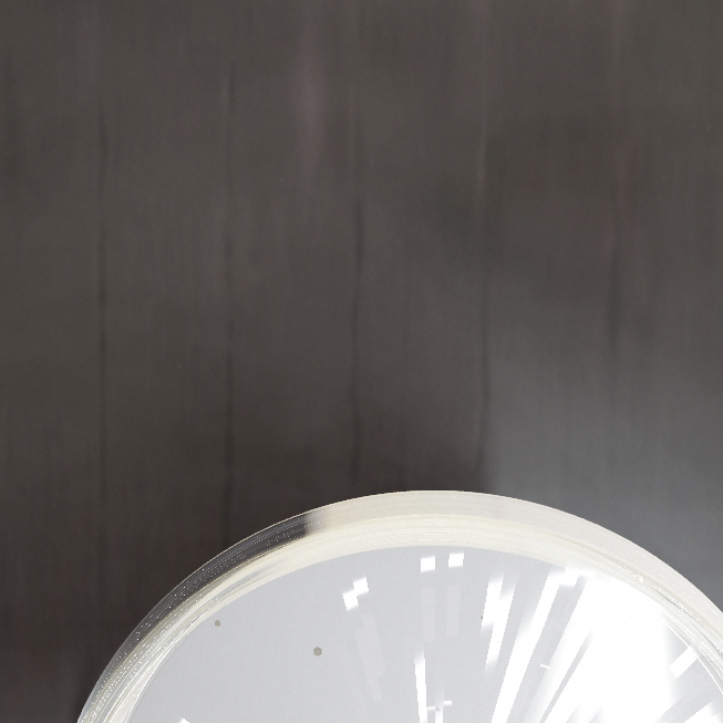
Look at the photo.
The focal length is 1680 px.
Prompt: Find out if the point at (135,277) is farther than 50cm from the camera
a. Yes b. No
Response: b.

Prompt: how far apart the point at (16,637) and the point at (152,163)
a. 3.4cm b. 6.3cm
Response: b.

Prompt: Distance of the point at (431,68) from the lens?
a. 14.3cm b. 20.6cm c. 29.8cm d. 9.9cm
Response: b.

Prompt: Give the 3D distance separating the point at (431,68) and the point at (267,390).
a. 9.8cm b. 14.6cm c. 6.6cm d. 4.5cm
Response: d.

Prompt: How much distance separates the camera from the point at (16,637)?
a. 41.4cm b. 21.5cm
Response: b.

